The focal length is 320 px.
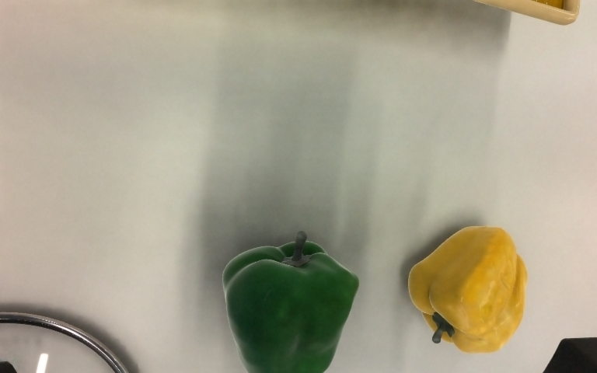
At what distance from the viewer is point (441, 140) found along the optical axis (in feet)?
0.895

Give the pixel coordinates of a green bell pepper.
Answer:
(271, 296)

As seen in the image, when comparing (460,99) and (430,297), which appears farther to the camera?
(460,99)

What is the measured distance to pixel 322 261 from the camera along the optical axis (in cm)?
19.3

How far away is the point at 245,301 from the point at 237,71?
15.8 cm

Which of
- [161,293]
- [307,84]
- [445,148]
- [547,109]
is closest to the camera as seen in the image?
[161,293]

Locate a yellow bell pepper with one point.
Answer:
(480, 281)

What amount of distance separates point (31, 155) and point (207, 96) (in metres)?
0.116

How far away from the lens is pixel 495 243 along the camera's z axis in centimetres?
22.3

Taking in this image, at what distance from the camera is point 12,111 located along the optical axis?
0.660 ft

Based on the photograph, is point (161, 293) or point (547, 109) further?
point (547, 109)

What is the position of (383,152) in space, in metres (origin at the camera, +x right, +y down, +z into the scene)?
(0.069, -0.027, 0.261)

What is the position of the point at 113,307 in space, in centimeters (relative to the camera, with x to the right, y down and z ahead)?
(-12.5, 8.2, 21.8)

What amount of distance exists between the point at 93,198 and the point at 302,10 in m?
0.199

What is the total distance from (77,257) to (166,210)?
0.063 meters

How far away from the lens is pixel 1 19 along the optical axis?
19.9 cm

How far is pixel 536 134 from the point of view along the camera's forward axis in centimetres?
29.6

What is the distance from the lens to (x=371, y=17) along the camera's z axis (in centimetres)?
25.5

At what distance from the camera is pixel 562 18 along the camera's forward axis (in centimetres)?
20.6
